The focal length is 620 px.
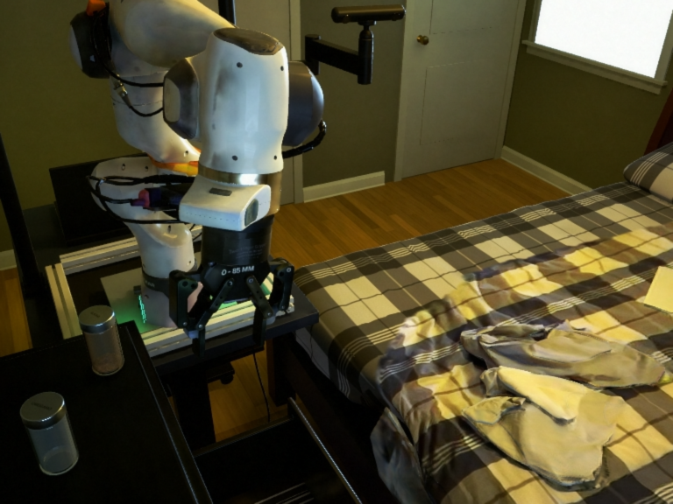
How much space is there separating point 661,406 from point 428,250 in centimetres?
91.3

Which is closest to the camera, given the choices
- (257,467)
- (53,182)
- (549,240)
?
(257,467)

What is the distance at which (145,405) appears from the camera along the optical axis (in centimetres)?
80.1

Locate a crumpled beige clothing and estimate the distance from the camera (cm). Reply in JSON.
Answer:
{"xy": [524, 430], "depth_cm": 144.0}

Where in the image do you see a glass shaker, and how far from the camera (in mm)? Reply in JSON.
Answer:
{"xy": [51, 440], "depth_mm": 675}

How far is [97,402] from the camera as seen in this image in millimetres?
805

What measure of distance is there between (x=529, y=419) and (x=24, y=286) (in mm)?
1278

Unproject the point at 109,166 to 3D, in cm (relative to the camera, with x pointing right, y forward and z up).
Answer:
(-44.1, 120.5, 16.6)

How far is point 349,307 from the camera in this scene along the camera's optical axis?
6.363 feet

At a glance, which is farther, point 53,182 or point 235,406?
point 235,406

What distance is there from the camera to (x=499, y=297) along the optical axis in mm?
1991

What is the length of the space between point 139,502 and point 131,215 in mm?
675

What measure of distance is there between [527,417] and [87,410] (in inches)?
40.98

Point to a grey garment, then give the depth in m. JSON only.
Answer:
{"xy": [567, 348], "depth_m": 1.673}

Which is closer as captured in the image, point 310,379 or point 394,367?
point 394,367

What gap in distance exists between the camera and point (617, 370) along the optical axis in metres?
1.660

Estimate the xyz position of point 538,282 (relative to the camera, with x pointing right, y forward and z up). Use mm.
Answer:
(676, 2077, -101)

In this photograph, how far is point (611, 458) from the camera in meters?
1.442

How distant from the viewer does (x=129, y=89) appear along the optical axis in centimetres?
107.9

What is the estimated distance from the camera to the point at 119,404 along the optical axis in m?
0.802
